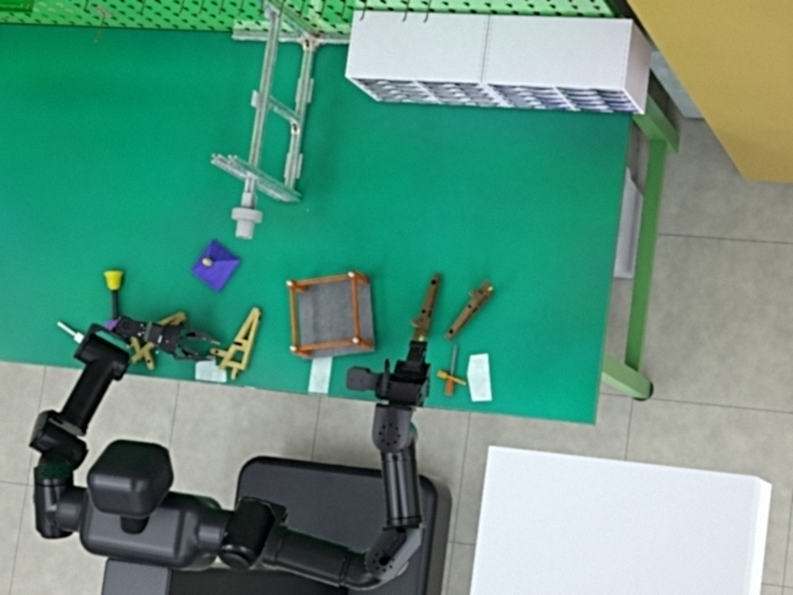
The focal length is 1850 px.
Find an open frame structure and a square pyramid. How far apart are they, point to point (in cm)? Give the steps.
Open frame structure: at (348, 305), depth: about 442.0 cm
Square pyramid: at (216, 269), depth: about 452.8 cm
Gap in the image plane: about 33.8 cm
Depth gap = 452.8 - 442.0 = 10.8 cm
Distance = sqrt(gap in the image plane^2 + depth gap^2) = sqrt(33.8^2 + 10.8^2) = 35.5 cm
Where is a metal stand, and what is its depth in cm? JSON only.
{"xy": [286, 193], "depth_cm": 443.1}
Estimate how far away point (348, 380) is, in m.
3.940
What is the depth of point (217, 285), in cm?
453.9
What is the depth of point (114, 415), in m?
5.505
